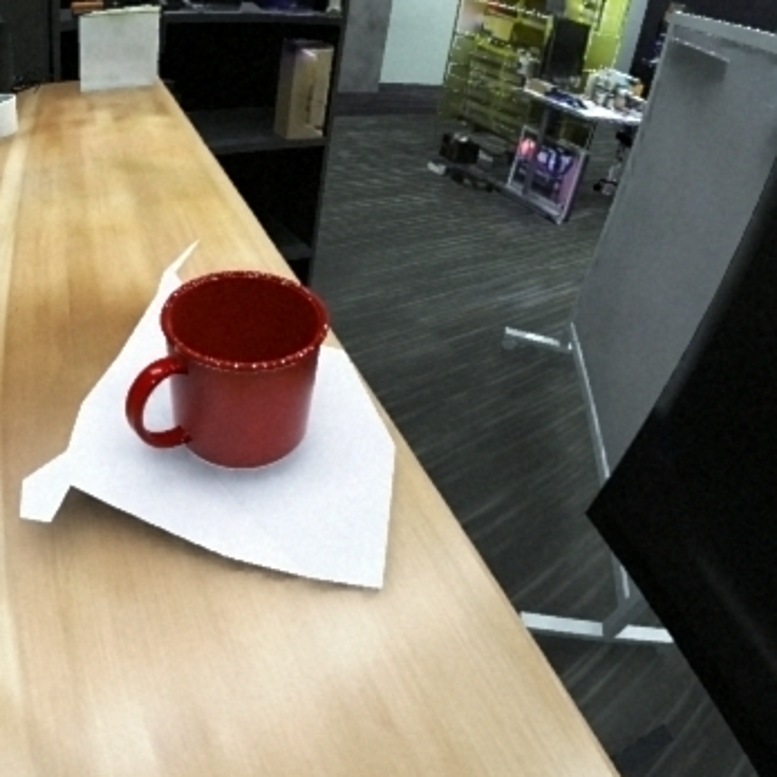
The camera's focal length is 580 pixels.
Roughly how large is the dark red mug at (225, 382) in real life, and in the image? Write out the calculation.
Real size: about 11.2 cm
Edges: (202, 461), (260, 271)
Apparent size = sqrt((260 - 202)^2 + (461 - 271)^2) = 199 px
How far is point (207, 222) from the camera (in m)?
0.555
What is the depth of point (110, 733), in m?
0.199
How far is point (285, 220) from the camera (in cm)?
229.2
